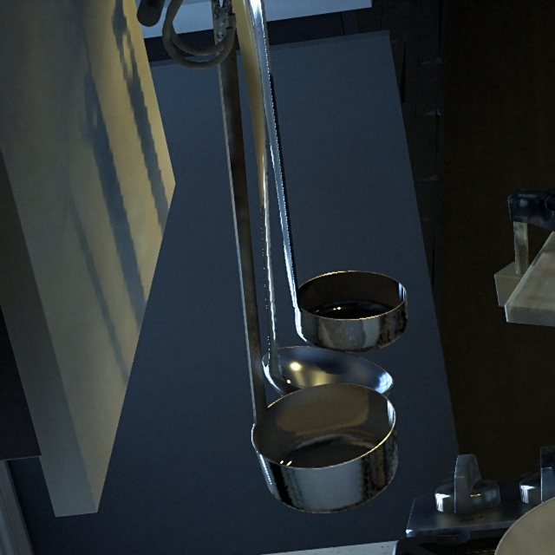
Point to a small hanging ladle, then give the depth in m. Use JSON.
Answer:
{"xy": [358, 295], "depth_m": 1.309}

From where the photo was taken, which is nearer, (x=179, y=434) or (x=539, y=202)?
(x=539, y=202)

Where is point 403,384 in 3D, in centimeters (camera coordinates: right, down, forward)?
(17.5, 14.9, 302.4)

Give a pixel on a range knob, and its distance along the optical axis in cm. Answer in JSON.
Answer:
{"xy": [448, 495], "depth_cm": 174.2}

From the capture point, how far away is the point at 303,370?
1250mm

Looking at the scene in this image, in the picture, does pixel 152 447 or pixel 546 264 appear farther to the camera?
pixel 152 447

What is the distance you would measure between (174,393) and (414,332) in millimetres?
353

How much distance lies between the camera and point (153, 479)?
313.6 centimetres

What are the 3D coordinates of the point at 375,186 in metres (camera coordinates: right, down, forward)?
(0.130, -0.121, 2.873)

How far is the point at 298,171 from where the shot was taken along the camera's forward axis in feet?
9.419

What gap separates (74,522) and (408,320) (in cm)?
60.3

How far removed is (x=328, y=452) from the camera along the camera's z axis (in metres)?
1.188

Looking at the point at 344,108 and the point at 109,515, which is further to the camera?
the point at 109,515

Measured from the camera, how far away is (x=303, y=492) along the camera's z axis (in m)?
1.130

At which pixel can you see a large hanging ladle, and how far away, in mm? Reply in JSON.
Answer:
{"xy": [336, 430], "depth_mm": 1193}

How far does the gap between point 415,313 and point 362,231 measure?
145 mm

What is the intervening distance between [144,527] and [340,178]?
2.123 feet

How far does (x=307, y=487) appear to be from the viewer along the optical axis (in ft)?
3.697

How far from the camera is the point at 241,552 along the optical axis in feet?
10.464

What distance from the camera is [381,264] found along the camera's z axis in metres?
2.932
